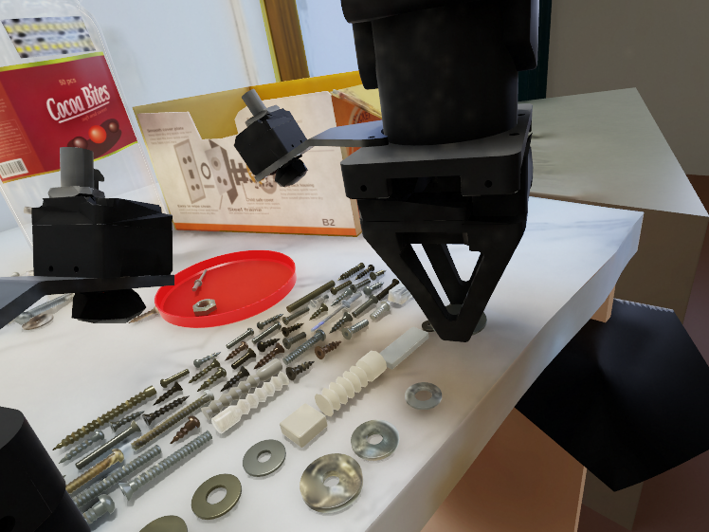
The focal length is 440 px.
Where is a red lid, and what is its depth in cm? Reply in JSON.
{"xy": [248, 296], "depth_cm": 32.8}
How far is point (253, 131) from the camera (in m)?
0.212
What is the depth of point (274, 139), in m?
0.211
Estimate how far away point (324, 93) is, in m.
0.353
